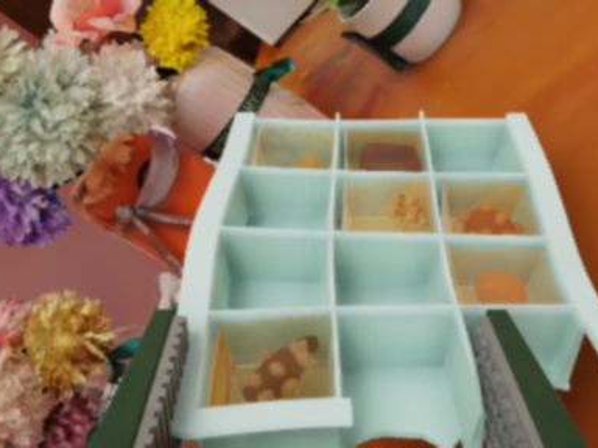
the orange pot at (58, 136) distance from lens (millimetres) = 317
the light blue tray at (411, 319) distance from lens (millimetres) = 172
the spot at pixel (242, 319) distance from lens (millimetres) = 172
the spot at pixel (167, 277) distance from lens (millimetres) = 501
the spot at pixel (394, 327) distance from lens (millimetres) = 173
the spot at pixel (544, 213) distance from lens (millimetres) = 207
